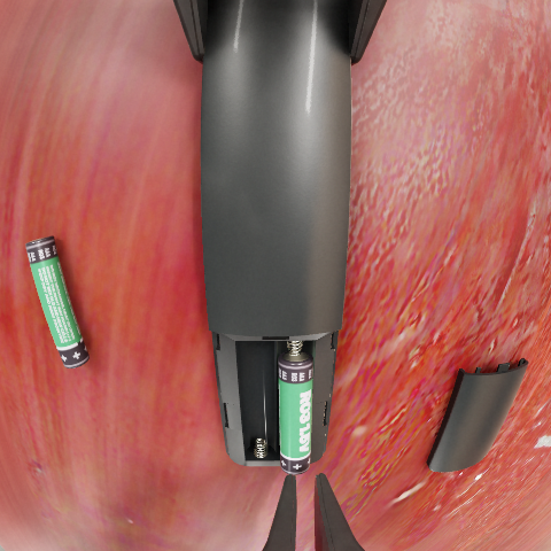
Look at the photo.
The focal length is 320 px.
- end effector tip to the black battery cover at <467, 431> distance: 73 mm
- EE-frame vertical error the spot at pixel <277, 495>: down by 37 mm
- gripper tip distance to the spot at pixel <350, 482>: 50 mm
